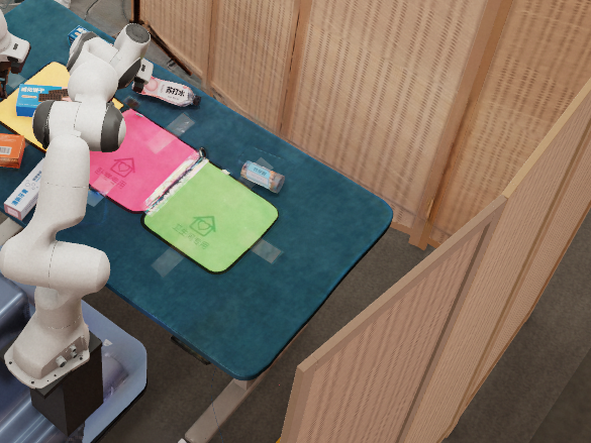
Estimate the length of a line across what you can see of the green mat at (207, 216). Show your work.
Physical size ~ 36.2 cm
Opposite edges: (146, 230), (270, 202)
Apparent size = sqrt((270 - 146)**2 + (230 - 202)**2) = 127 px
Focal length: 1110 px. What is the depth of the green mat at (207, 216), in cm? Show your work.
Distance = focal length * physical size / apparent size = 1110 * 36.2 / 127 = 316.4 cm
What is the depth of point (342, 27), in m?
3.383
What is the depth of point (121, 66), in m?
2.896
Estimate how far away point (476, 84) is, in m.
3.290
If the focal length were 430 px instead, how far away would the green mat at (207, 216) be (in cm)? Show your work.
Distance = focal length * physical size / apparent size = 430 * 36.2 / 127 = 122.6 cm
